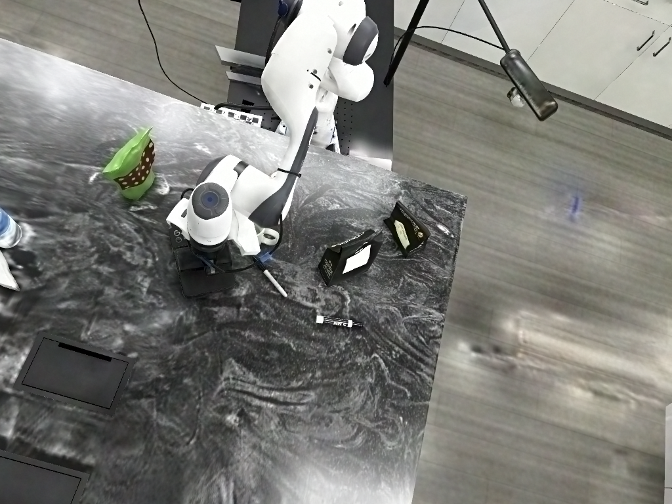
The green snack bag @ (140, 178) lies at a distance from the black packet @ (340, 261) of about 1.8 ft.
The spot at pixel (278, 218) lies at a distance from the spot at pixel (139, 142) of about 1.4 ft.
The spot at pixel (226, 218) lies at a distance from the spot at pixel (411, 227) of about 1.9 ft.
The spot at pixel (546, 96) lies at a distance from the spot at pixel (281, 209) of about 2.1 ft.
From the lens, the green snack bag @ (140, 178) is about 4.7 ft away.
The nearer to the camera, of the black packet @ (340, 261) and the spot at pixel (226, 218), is the spot at pixel (226, 218).
